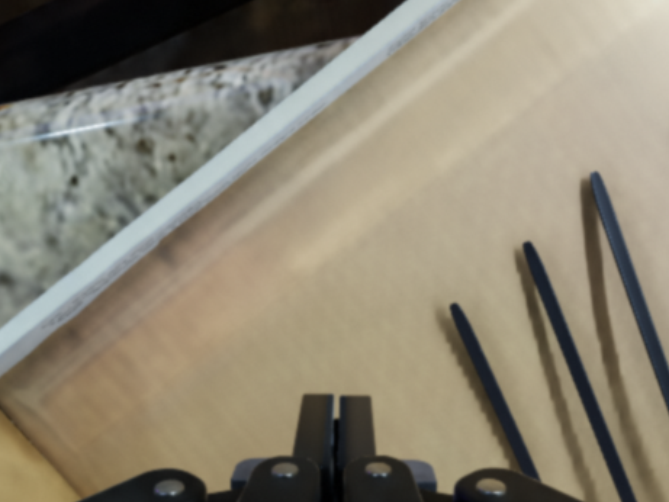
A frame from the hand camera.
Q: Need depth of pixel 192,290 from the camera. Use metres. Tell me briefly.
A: Somewhere near 0.237 meters.
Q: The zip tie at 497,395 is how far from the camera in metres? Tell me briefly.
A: It's 0.233 meters away.
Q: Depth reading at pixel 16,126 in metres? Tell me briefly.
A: Its depth is about 0.235 meters.
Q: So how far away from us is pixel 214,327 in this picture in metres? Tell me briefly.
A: 0.239 meters, roughly.
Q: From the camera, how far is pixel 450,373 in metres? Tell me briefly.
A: It's about 0.237 meters away.
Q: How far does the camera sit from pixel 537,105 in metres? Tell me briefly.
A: About 0.224 meters.
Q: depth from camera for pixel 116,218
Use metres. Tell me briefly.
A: It's 0.237 meters away.
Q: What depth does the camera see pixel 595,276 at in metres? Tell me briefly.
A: 0.231 meters, roughly.
